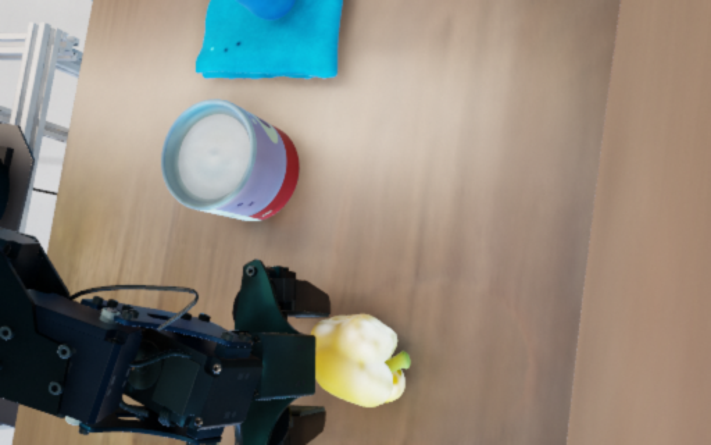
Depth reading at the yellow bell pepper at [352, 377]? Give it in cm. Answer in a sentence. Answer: Along the camera's viewing axis, the yellow bell pepper at [352, 377] is 42 cm out.
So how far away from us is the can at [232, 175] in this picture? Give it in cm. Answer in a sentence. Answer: The distance between the lens and the can at [232, 175] is 47 cm.
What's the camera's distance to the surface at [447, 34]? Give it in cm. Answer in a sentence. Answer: The distance from the camera to the surface at [447, 34] comes out to 48 cm.
